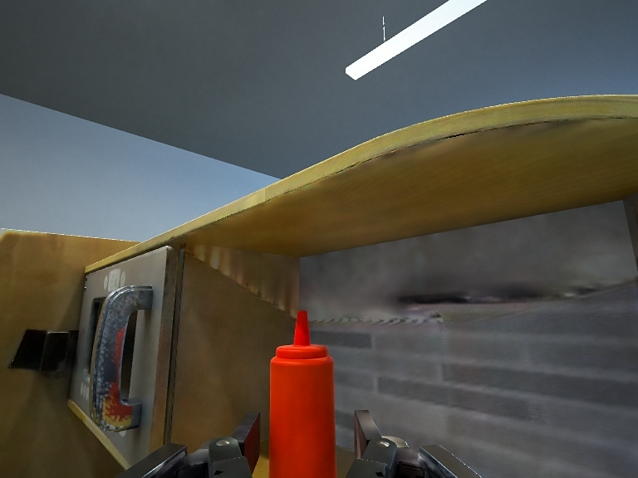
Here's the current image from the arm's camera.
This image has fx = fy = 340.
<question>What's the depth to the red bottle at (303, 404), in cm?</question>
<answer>About 16.3 centimetres from the camera.</answer>
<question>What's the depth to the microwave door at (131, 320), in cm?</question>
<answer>About 33.4 centimetres from the camera.</answer>
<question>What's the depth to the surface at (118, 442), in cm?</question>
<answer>About 28.4 centimetres from the camera.</answer>
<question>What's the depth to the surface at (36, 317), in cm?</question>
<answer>About 44.4 centimetres from the camera.</answer>
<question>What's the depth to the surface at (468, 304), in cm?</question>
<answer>About 22.8 centimetres from the camera.</answer>
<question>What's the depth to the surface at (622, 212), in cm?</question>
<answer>About 17.8 centimetres from the camera.</answer>
